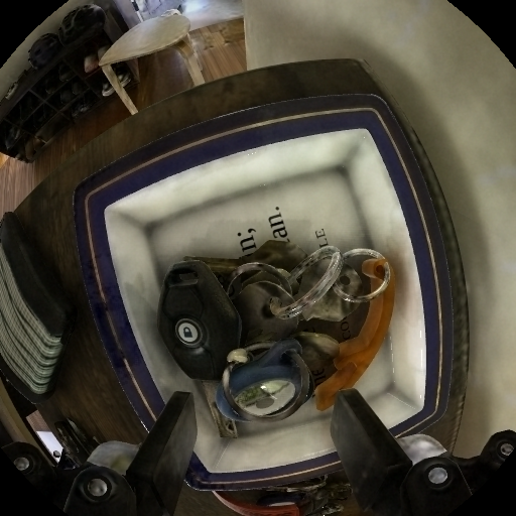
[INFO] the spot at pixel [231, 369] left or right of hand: left
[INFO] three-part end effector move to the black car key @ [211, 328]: left by 0.02 m, up by 0.03 m and forward by 0.01 m
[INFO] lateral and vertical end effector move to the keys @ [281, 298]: right by 0.01 m and up by 0.04 m
